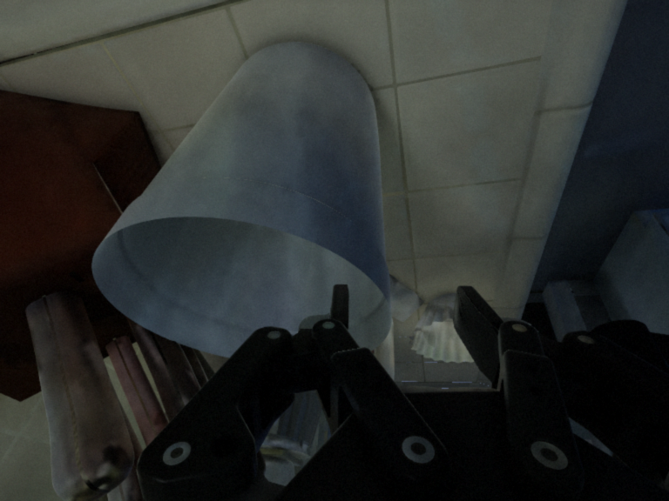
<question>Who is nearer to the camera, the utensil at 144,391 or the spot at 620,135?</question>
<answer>the utensil at 144,391</answer>
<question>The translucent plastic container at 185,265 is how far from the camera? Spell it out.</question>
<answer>two hundred twenty-eight millimetres</answer>
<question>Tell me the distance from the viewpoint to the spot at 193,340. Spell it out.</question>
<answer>two hundred eighteen millimetres</answer>
